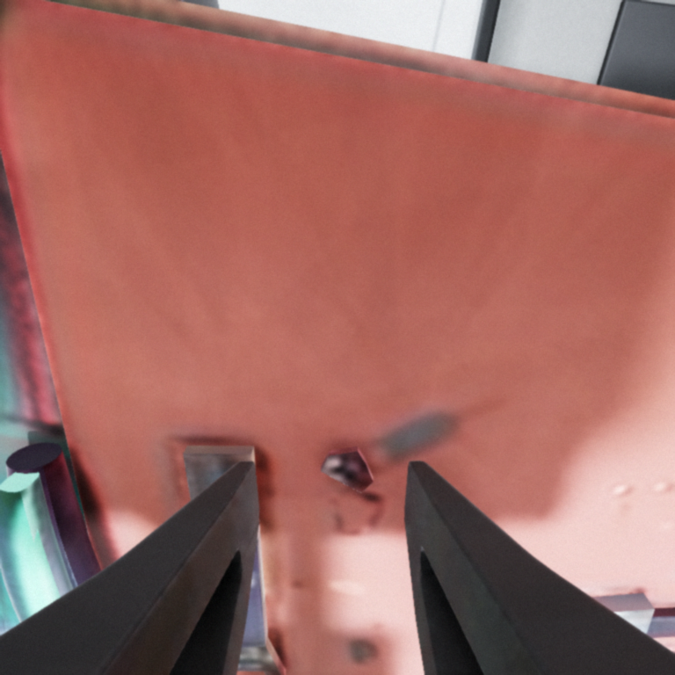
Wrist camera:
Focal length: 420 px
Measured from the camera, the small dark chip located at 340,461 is 3.5 in away.
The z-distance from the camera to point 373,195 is 2.8 in.
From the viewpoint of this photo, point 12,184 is 2.8 in away.
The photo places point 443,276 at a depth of 3.0 in.
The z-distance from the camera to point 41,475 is 3.5 in.
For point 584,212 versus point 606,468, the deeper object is point 606,468.
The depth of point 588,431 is 3.5 in.
